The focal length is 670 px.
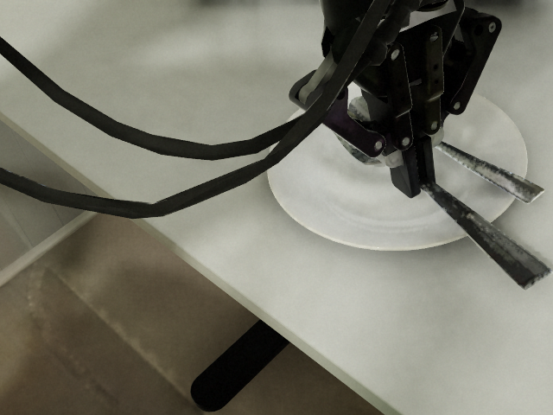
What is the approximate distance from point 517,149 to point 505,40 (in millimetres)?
156

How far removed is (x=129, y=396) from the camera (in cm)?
122.2

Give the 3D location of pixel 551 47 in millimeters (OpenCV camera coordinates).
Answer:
(221, -129, 535)

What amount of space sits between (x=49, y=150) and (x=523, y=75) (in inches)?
14.83

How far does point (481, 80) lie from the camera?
1.698 feet

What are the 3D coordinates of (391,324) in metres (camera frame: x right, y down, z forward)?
(0.065, 0.066, 0.376)

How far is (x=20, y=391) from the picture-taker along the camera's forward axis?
126.4 cm

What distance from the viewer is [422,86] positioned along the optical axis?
0.370m

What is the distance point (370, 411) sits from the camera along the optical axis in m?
1.135

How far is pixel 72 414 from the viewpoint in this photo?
1.213 metres

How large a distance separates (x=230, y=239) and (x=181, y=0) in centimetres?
33.7

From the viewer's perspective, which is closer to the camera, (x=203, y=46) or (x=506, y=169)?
(x=506, y=169)

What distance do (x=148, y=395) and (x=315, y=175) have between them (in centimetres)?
87.7

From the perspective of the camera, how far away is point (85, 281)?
1.432 m

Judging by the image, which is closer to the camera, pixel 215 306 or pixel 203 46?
pixel 203 46

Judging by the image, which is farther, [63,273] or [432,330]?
[63,273]

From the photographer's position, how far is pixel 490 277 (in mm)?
389
